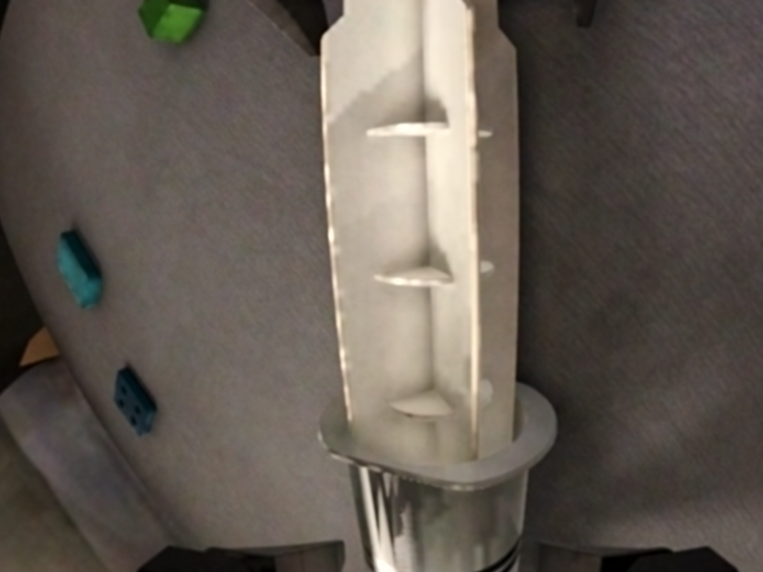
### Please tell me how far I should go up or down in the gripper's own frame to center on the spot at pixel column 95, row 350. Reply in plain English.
In gripper coordinates, the vertical correction needed to align with the spot at pixel column 95, row 350 is 8.7 cm up.

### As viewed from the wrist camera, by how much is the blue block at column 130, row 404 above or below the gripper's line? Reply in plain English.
In the end effector frame, the vertical misalignment between the approach axis and the blue block at column 130, row 404 is 4.3 cm up.

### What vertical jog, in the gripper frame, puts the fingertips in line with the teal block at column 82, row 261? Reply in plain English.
In the end effector's frame, the teal block at column 82, row 261's up/down displacement from the approach line is 16.1 cm up.

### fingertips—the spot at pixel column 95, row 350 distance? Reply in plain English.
The spot at pixel column 95, row 350 lies roughly 36.2 cm from the fingertips.

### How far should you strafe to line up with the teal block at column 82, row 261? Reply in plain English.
The side-to-side move that centers the gripper on the teal block at column 82, row 261 is 29.0 cm left.

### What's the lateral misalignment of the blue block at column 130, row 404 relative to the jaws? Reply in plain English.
Taken left-right from the claw, the blue block at column 130, row 404 is located 25.5 cm left.

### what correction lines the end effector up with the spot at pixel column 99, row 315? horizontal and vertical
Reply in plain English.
Lining the jaws up with the spot at pixel column 99, row 315 requires a translation of 29.3 cm left and 11.7 cm up.

